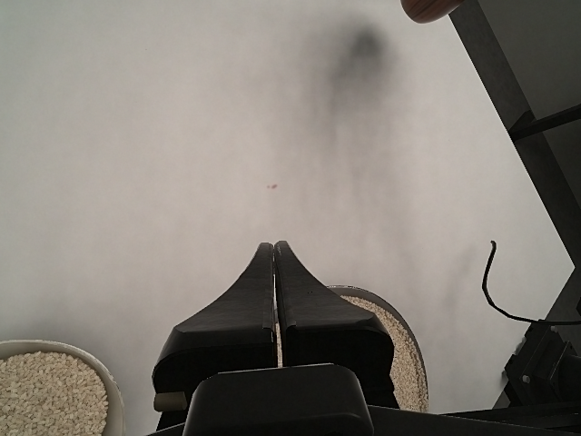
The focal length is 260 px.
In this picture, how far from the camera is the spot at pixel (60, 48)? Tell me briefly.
230 millimeters, roughly.
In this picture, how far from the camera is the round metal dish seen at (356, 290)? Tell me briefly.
270 millimeters, roughly.
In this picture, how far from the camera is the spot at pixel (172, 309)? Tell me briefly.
238 millimeters, roughly.
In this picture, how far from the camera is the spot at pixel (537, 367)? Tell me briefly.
382 millimeters, roughly.
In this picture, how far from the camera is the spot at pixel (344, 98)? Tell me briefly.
343 millimeters, roughly.
